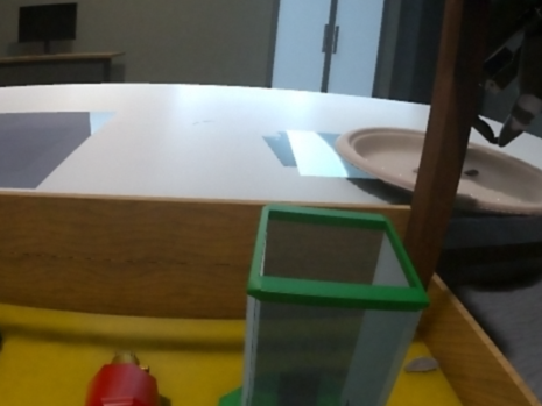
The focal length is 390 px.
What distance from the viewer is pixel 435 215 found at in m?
0.18

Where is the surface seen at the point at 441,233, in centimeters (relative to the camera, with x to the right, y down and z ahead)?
(8.7, 1.6, 18.8)

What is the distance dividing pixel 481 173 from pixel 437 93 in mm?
223

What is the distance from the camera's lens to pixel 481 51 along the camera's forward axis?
153mm

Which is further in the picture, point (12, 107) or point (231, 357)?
point (12, 107)

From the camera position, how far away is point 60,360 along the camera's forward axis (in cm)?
16.3

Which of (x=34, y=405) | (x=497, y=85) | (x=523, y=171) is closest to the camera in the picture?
(x=34, y=405)

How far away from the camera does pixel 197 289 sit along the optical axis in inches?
7.89

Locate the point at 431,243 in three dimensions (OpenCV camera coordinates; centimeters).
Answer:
(8.3, 2.1, 19.0)

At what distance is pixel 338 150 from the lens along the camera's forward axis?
30.9 centimetres

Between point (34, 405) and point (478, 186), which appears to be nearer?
point (34, 405)

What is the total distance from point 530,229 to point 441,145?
0.553 ft

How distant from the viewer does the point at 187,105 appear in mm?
557

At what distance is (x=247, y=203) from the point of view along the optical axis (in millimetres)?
185

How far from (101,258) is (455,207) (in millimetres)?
232

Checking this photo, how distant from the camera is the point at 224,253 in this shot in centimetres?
19.4

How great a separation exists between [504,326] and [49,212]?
285 mm
